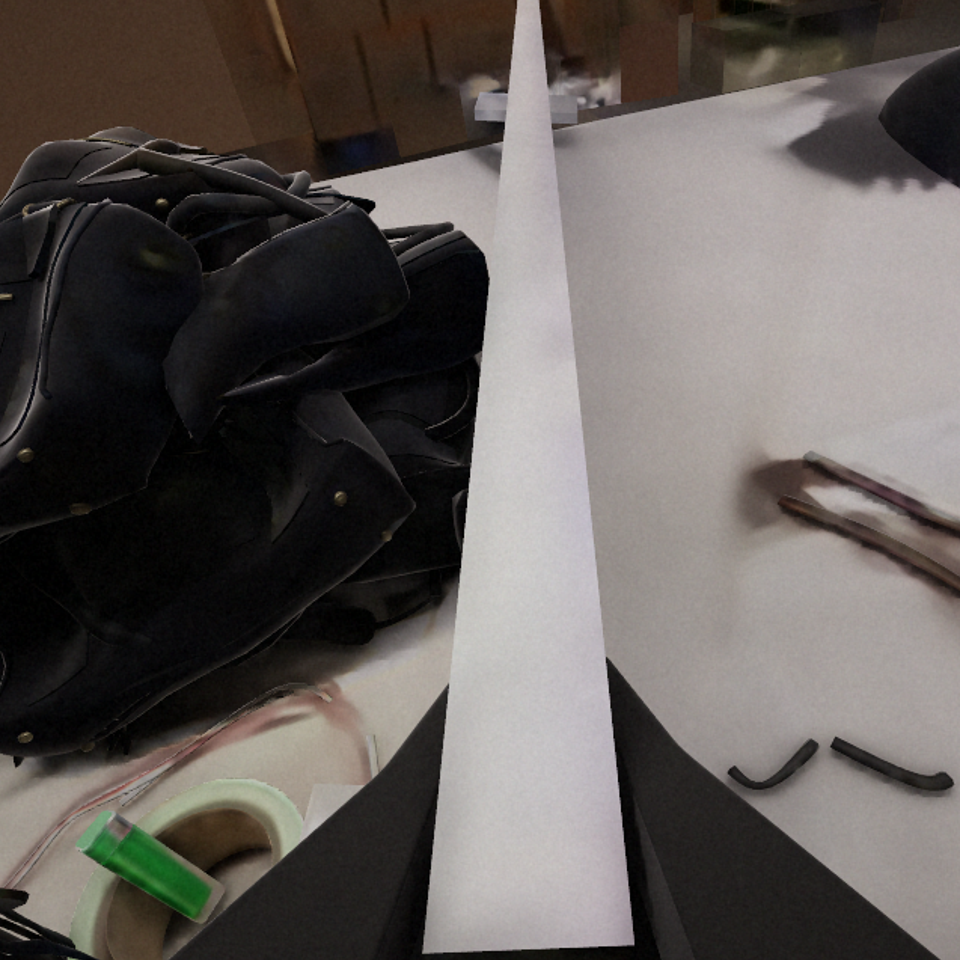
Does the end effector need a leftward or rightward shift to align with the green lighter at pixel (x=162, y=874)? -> Left.
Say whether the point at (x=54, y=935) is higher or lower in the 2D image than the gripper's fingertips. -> Lower.
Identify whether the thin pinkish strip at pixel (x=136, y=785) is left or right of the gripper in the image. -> Left.
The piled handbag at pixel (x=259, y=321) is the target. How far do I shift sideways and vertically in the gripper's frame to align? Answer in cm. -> 18.0 centimetres left, then 2.7 centimetres down.
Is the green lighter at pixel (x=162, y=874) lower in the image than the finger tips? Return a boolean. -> True.
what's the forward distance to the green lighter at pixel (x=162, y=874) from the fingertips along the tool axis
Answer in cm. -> 12.8 centimetres.
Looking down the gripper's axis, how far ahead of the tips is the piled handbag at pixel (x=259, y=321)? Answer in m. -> 0.383 metres.
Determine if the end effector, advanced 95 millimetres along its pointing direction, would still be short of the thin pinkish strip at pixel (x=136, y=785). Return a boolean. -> True
